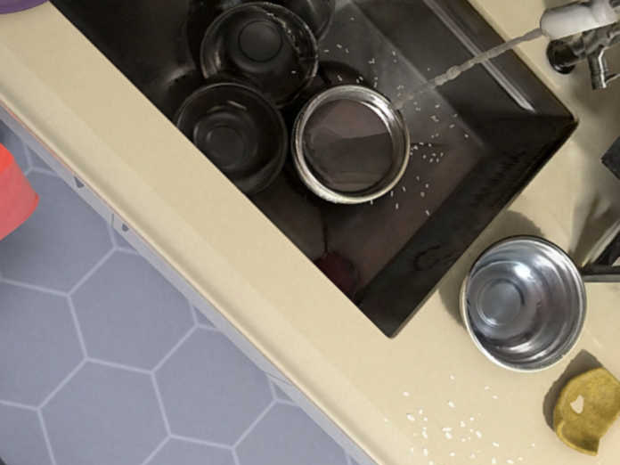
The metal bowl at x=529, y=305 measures 145 millimetres across.
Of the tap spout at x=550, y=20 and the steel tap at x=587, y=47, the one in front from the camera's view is the tap spout.
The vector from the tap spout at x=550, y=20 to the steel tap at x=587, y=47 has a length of 243 millimetres.
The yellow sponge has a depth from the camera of 880 millimetres.
